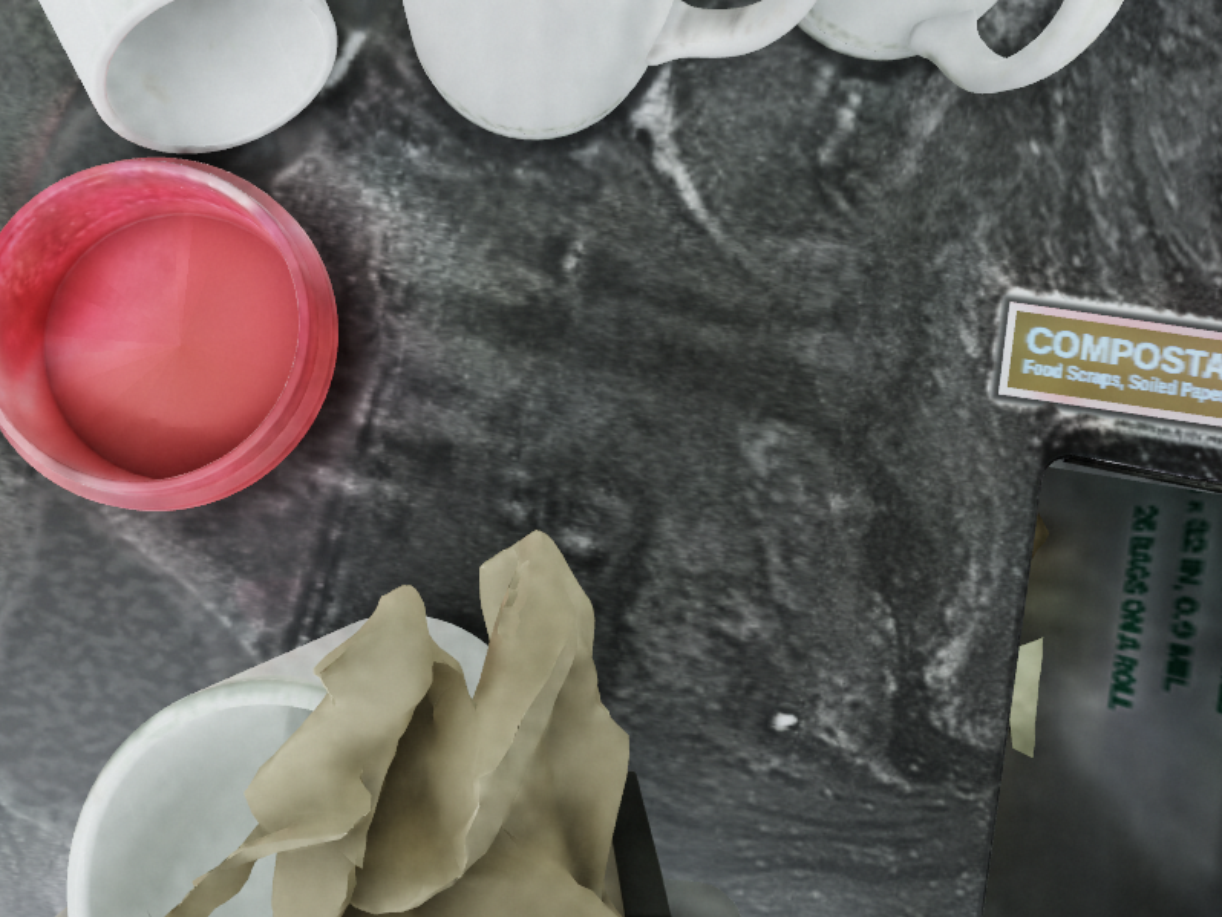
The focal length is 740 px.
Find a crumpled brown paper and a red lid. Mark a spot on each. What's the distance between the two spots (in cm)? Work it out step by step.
Crumpled brown paper: at (467, 833), depth ≈ 7.9 cm
Red lid: at (189, 374), depth ≈ 22.0 cm
Difference across the image ≈ 11.5 cm
Depth difference = 22.0 - 7.9 = 14.1 cm
Straight-line distance = √(difference across the image² + depth difference²) = √(11.5² + 14.1²) = 18.2 cm
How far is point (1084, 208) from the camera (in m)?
0.229
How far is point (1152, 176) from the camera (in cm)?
22.9
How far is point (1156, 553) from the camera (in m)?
0.383
